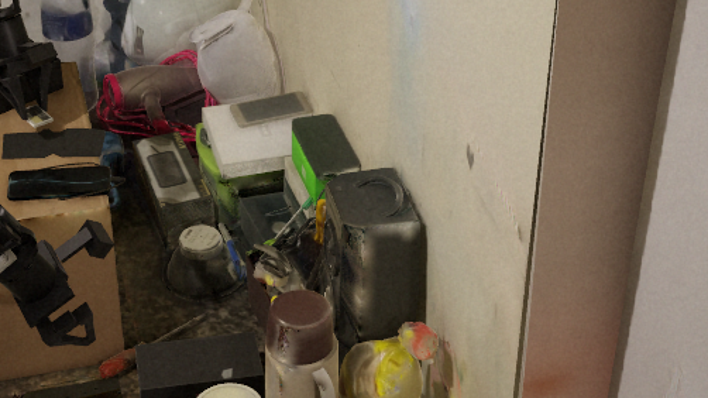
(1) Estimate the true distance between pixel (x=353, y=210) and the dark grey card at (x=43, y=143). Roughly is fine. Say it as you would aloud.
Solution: Fifty-two centimetres.
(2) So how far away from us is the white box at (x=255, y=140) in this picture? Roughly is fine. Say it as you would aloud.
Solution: Two hundred sixty-four centimetres.
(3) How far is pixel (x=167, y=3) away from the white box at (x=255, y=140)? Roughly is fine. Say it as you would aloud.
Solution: Forty-seven centimetres.
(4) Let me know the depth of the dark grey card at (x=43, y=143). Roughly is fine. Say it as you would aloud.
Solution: Two hundred thirty-three centimetres.
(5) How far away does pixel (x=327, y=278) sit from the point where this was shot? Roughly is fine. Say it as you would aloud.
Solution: Two hundred twenty-eight centimetres.
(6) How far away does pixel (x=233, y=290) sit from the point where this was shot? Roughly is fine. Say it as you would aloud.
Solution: Two hundred fifty-two centimetres.
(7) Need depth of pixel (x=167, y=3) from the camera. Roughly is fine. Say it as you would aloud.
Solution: Two hundred ninety-six centimetres.
